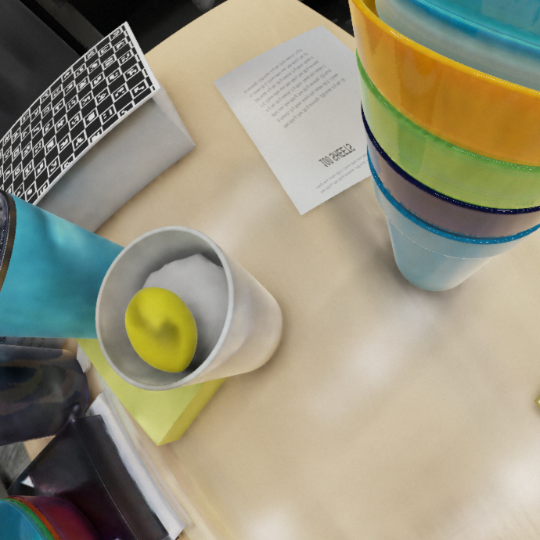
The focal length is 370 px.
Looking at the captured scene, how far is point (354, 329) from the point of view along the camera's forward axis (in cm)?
27.6

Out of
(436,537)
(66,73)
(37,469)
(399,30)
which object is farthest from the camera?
(66,73)

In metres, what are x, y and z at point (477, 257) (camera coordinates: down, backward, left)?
(-0.009, -0.144, -0.088)

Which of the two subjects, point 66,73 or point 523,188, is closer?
point 523,188

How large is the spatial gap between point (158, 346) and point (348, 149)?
0.771ft

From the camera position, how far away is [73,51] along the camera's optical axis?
616mm

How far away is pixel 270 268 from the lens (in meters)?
0.312

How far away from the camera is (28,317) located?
19.9cm

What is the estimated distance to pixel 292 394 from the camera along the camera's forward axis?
278 mm

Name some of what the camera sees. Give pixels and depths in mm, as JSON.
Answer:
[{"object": "green plastic tumbler", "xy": [536, 185], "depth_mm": 81}, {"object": "leaflet", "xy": [286, 99], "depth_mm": 356}, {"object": "toy lemon", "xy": [160, 331], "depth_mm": 181}]

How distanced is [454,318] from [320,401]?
0.400 feet

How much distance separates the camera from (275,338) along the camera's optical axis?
0.885ft

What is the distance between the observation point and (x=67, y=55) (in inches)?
24.05

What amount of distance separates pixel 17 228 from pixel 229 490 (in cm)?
25.3

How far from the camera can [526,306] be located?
0.239 metres

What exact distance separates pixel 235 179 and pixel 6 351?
0.848 ft

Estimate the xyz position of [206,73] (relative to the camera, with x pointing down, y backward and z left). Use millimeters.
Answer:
(-237, -407, 84)

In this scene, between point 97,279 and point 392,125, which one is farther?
point 97,279
